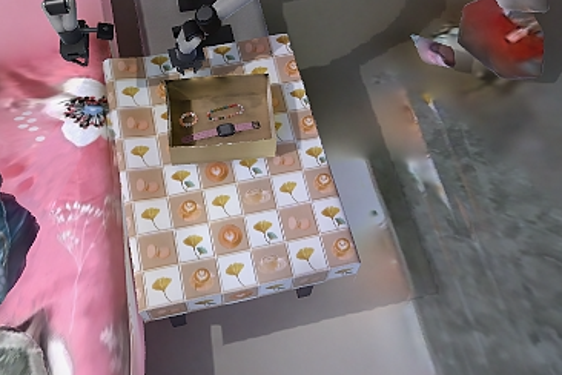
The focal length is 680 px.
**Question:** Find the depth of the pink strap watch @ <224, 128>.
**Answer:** 2.05 metres

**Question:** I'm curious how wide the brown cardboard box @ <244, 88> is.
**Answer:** 0.32 metres

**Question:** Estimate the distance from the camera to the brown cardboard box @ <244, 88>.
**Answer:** 2.09 metres

